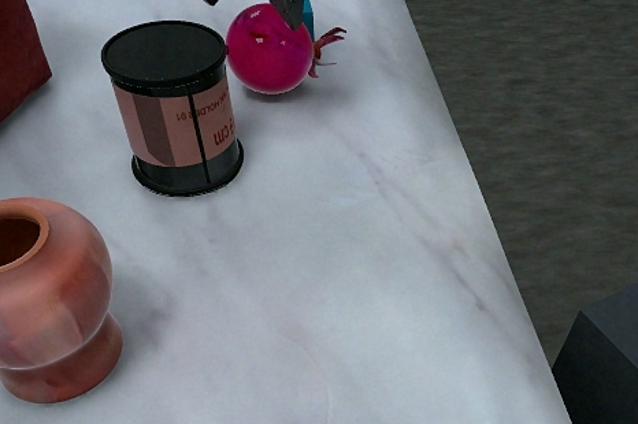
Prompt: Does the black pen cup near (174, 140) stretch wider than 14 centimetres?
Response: no

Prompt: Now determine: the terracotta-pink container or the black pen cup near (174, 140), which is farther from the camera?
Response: black pen cup

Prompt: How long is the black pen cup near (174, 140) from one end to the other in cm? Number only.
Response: 13.3

